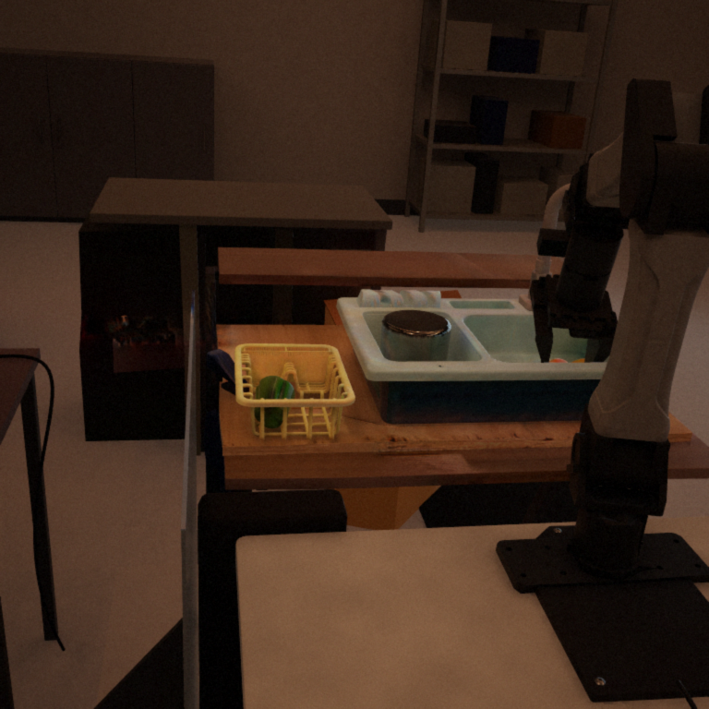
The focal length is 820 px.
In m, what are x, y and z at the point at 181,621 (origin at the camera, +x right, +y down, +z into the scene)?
(-0.280, 0.432, 1.324)

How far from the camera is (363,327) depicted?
1.052 metres

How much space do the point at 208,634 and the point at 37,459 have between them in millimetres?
748

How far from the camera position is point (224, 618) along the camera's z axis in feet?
2.808

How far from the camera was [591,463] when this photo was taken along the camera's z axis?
29.66 inches

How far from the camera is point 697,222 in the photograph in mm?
665

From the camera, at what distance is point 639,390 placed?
719mm

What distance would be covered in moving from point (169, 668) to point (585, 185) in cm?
101.0

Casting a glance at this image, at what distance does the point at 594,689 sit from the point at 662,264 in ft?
1.125

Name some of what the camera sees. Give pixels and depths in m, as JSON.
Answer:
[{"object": "yellow dish rack", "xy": [297, 362], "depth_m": 1.043}]

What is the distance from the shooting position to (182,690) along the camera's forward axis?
4.514 ft

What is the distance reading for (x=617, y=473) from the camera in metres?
0.756

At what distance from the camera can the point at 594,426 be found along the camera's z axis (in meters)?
0.755

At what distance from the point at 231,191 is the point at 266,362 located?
1414mm

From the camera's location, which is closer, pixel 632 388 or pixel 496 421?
pixel 632 388

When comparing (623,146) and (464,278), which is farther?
(464,278)

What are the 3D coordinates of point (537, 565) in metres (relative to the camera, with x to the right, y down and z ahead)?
(0.176, 0.202, 0.785)

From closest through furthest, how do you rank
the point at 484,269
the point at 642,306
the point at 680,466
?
1. the point at 642,306
2. the point at 680,466
3. the point at 484,269
